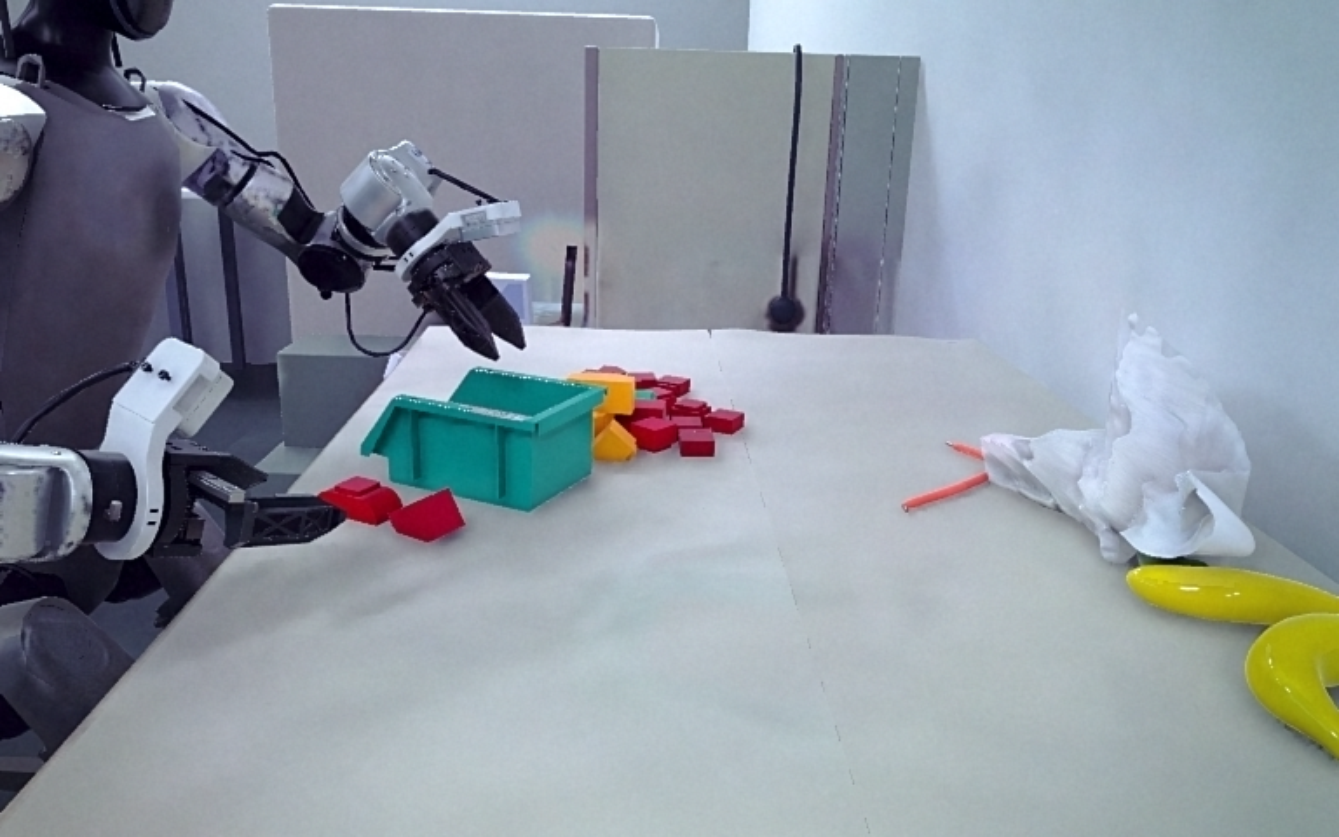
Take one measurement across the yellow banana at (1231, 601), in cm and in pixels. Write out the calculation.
True size ≈ 3.4 cm
Edge pixels: (1230, 620), (1235, 568)
Size in pixels = √((1235 - 1230)² + (620 - 568)²) = 52 px
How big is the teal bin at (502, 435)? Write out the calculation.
True size ≈ 17.9 cm
Edge pixels: (383, 410), (592, 455)
Size in pixels = √((592 - 383)² + (455 - 410)²) = 214 px
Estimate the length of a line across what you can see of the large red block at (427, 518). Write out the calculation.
True size ≈ 4.9 cm
Edge pixels: (397, 533), (456, 506)
Size in pixels = √((456 - 397)² + (533 - 506)²) = 65 px
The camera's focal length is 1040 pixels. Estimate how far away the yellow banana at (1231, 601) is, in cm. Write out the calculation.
Depth = focal length × true size / size in pixels = 1040 × 3.4 / 52 = 68.0 cm
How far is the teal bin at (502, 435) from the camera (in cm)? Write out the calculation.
Depth = focal length × true size / size in pixels = 1040 × 17.9 / 214 = 87.0 cm
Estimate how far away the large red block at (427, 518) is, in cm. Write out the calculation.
Depth = focal length × true size / size in pixels = 1040 × 4.9 / 65 = 78.4 cm
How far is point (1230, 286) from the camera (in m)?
0.906
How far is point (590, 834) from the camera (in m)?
0.474
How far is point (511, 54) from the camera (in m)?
2.456
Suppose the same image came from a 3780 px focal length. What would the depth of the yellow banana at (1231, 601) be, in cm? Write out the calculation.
Depth = focal length × true size / size in pixels = 3780 × 3.4 / 52 = 247.2 cm
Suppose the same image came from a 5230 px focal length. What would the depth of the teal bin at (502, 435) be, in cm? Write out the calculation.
Depth = focal length × true size / size in pixels = 5230 × 17.9 / 214 = 437.5 cm
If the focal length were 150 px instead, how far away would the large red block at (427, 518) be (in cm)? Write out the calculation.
Depth = focal length × true size / size in pixels = 150 × 4.9 / 65 = 11.3 cm
